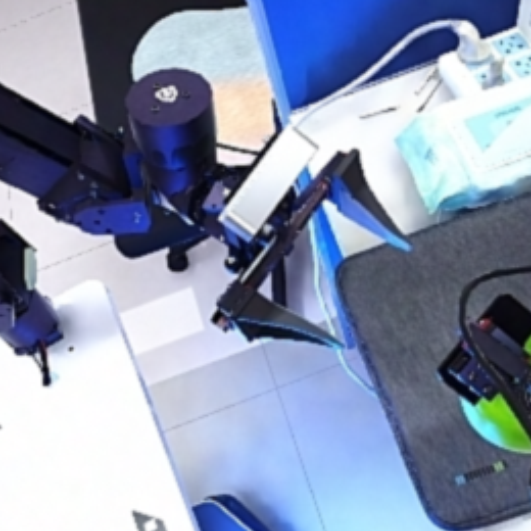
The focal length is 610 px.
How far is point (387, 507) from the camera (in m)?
1.235
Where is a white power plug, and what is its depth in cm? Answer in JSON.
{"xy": [480, 52], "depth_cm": 70.6}
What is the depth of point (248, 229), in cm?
37.9
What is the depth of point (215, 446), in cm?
137.3
